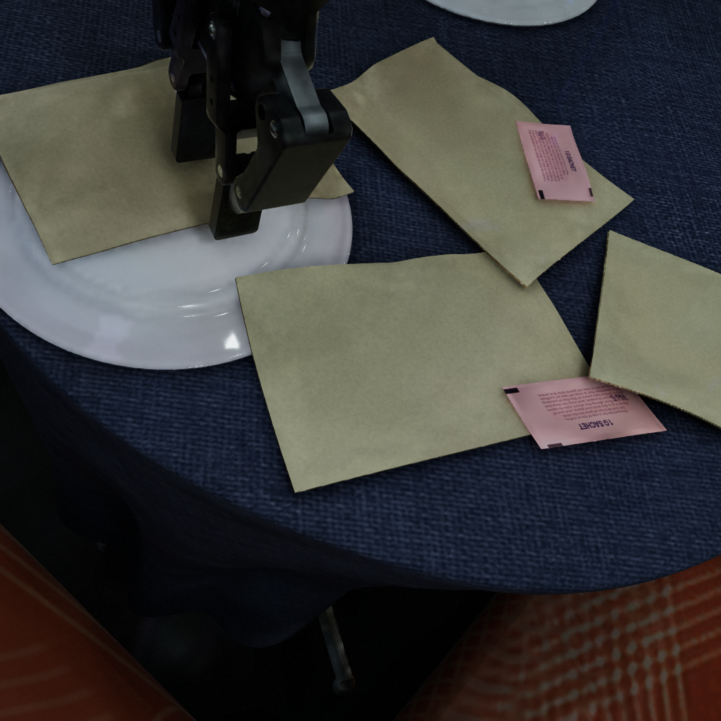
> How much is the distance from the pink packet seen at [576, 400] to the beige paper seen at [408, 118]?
7.7 in
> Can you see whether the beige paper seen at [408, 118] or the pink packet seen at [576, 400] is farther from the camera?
The beige paper
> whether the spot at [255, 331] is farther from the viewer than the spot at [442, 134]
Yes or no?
No
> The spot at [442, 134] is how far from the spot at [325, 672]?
28.9 in
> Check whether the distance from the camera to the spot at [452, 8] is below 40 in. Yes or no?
Yes
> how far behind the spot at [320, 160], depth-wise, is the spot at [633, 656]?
13.1 in
